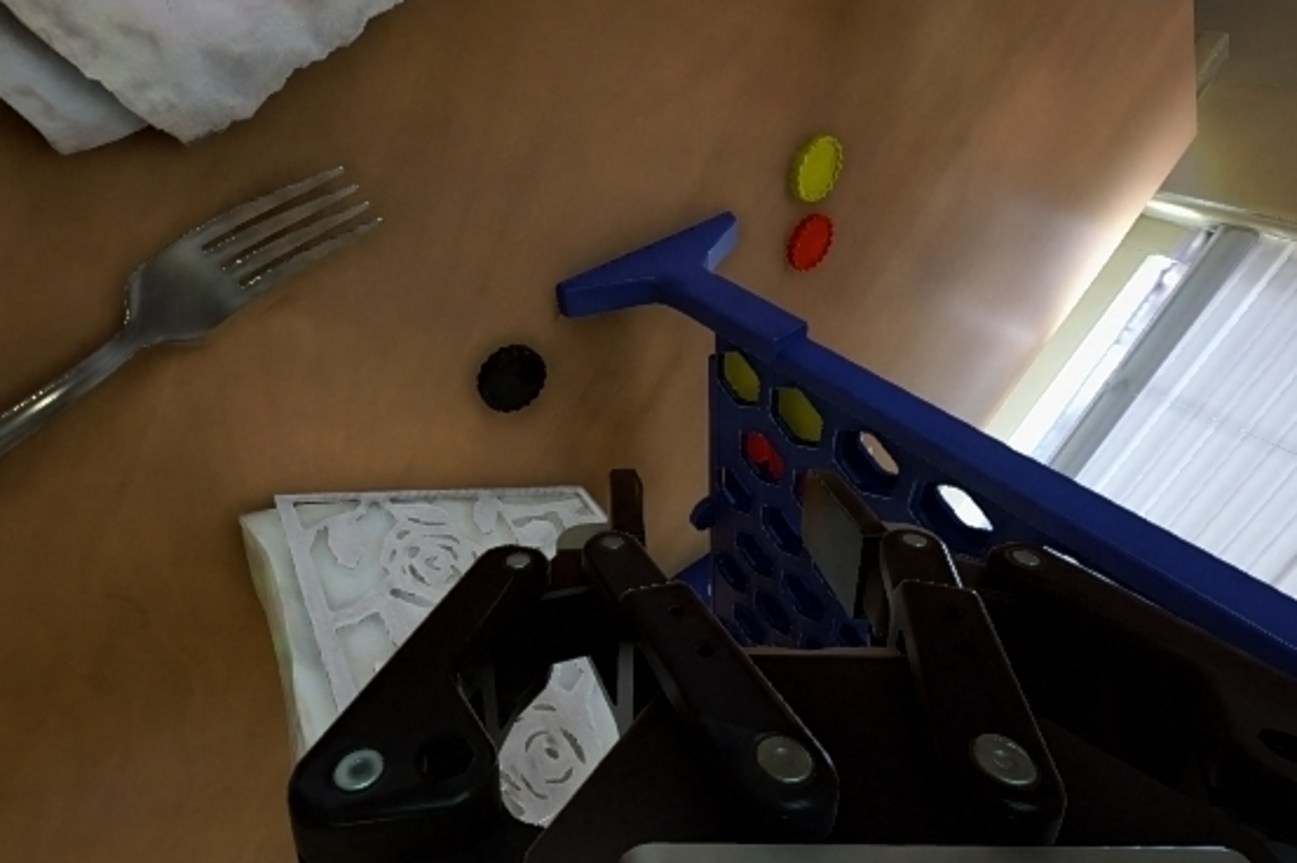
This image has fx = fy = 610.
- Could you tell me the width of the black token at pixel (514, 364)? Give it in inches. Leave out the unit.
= 1.2
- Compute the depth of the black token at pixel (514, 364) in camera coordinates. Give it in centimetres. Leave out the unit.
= 26.6
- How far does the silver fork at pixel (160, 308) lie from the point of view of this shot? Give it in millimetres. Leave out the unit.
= 182
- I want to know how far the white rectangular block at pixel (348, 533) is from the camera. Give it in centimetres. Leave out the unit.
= 23.5
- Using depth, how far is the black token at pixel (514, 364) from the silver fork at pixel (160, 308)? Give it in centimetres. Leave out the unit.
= 12.6
